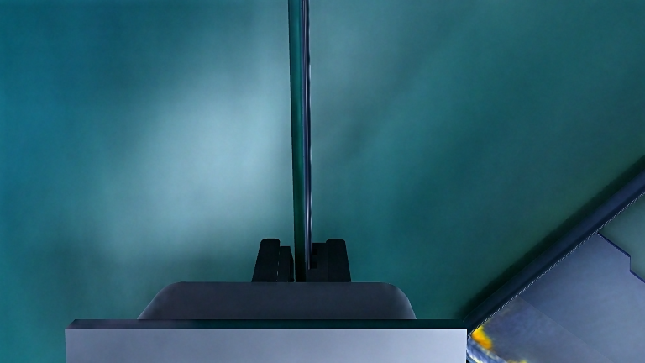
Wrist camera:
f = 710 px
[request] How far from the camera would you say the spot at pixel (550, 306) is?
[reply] 18.8 centimeters.
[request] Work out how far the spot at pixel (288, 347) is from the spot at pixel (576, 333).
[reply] 16.4 centimeters.
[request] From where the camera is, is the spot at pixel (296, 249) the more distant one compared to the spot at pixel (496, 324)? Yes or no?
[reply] No.
